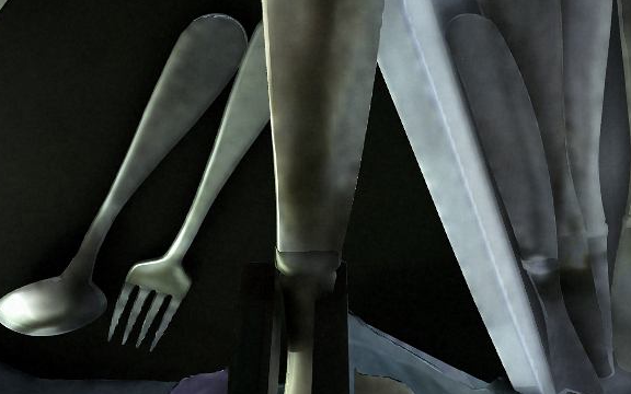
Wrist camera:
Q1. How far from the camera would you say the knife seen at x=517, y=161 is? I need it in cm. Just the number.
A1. 18.8

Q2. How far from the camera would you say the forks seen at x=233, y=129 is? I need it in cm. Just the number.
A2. 18.8

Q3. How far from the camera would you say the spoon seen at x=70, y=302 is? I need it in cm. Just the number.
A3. 22.8

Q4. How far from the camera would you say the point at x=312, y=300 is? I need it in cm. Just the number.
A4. 12.1

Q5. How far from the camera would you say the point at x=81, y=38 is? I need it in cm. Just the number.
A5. 17.4

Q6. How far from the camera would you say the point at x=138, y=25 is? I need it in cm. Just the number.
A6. 17.1

